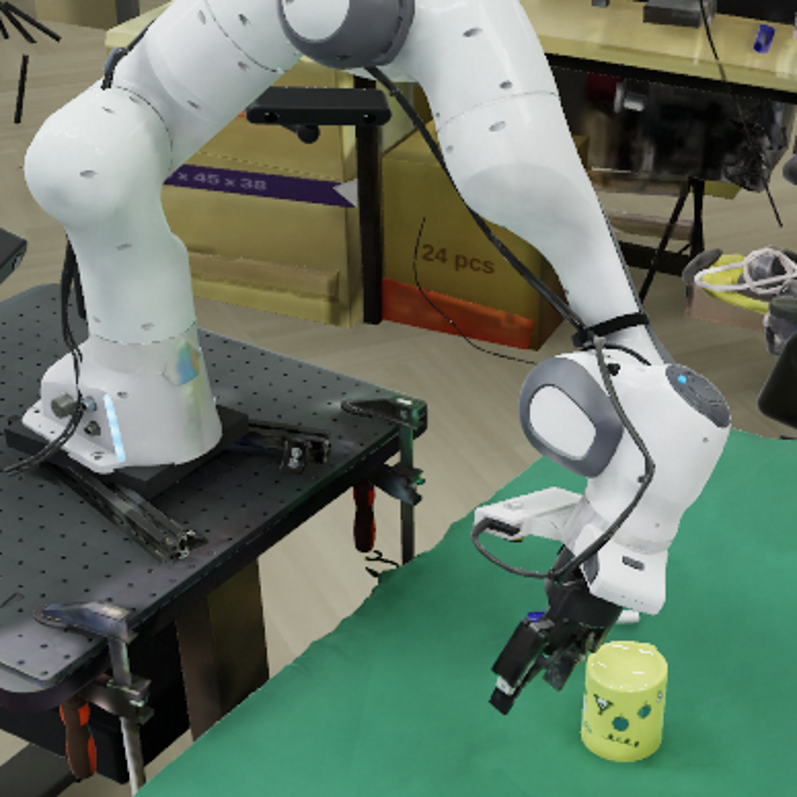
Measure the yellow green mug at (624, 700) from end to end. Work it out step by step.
Real size ~ 12.6 cm
Edge pixels: (619, 761), (629, 641)
Size in the image = sqrt((629 - 619)**2 + (761 - 641)**2) = 120 px
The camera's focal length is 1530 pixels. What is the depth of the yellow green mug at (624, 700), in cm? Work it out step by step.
Depth = focal length * real size / size in the image = 1530 * 12.6 / 120 = 160.7 cm
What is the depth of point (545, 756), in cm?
159.2
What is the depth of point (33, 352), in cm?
195.9
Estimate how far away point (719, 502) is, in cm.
197.5
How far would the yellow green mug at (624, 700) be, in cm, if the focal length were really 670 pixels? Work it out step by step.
Depth = focal length * real size / size in the image = 670 * 12.6 / 120 = 70.3 cm
